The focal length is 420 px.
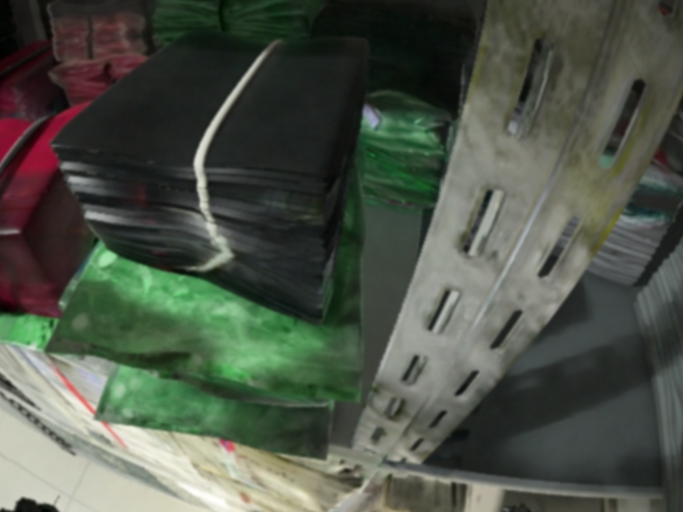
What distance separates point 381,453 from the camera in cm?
30.7

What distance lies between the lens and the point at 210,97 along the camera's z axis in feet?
0.820

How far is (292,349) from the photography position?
0.239m

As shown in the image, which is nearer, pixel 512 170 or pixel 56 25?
pixel 512 170

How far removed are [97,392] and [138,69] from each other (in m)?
0.370

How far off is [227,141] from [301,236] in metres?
0.064

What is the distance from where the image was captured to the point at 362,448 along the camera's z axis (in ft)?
1.009

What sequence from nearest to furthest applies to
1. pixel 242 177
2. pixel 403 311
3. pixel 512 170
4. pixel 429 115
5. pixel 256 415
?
pixel 512 170, pixel 403 311, pixel 242 177, pixel 256 415, pixel 429 115

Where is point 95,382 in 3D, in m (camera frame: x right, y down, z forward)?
(-0.272, 0.143, 0.394)

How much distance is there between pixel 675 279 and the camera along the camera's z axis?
1.226 feet

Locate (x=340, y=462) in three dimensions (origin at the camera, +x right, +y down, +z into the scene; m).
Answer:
(0.002, 0.185, 0.346)

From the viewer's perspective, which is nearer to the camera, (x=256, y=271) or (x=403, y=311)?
(x=403, y=311)

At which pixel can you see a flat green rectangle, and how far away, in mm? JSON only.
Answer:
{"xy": [162, 319], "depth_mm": 242}

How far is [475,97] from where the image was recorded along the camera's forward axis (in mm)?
106

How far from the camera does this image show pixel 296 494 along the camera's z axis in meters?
0.449

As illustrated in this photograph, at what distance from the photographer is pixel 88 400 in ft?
1.547

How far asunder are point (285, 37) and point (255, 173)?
320 millimetres

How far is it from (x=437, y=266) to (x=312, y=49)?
246 mm
